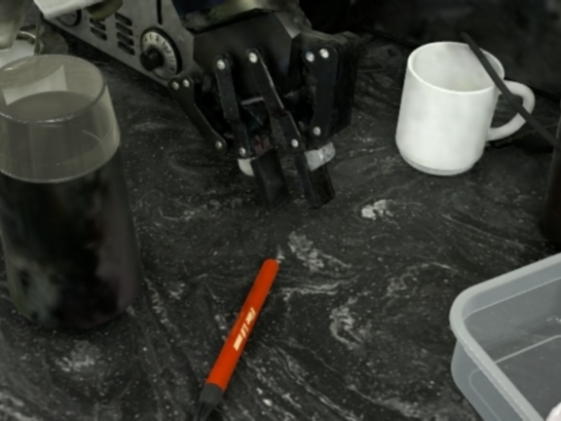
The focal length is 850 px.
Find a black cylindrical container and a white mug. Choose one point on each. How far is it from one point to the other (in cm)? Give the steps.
Black cylindrical container: at (51, 233), depth ~ 53.9 cm
White mug: at (457, 139), depth ~ 69.7 cm
Offset across the image ~ 30.8 cm
Depth offset = 69.7 - 53.9 = 15.8 cm
Total distance = sqrt(offset across the image**2 + depth offset**2) = sqrt(30.8**2 + 15.8**2) = 34.6 cm
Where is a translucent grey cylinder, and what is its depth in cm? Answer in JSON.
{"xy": [41, 126], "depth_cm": 49.0}
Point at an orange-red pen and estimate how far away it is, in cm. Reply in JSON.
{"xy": [219, 374], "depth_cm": 55.5}
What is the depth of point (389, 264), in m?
0.652
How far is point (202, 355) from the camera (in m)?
0.584
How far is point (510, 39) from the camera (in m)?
0.818
